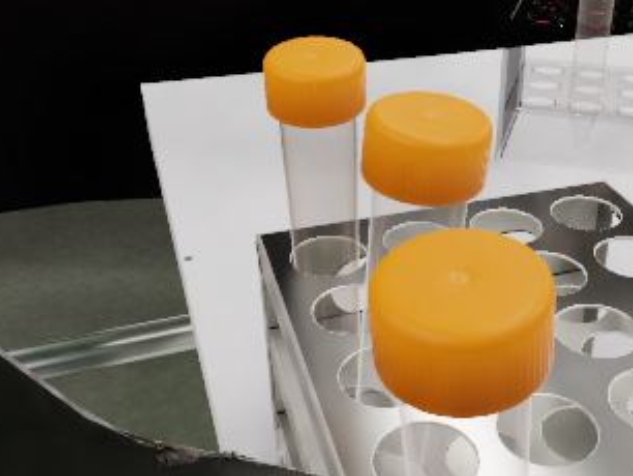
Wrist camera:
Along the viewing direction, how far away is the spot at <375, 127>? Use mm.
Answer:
127 millimeters
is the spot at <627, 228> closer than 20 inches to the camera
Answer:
yep
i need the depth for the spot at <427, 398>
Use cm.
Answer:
8.8 centimeters
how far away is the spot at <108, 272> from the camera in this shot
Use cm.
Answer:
161.7 centimeters
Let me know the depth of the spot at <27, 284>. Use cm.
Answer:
159.2 centimeters
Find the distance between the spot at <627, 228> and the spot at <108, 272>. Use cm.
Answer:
148.7 centimeters
